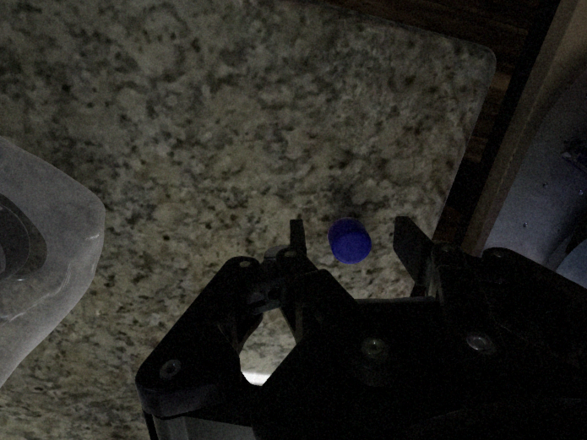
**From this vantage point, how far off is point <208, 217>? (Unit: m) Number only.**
0.22

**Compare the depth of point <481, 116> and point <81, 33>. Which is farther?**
point <481, 116>

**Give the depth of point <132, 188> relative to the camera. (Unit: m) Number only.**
0.21

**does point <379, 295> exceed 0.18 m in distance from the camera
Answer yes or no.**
Yes

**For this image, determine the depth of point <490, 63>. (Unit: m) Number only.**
0.19

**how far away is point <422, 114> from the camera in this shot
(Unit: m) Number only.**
0.20

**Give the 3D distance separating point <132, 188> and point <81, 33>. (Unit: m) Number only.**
0.10

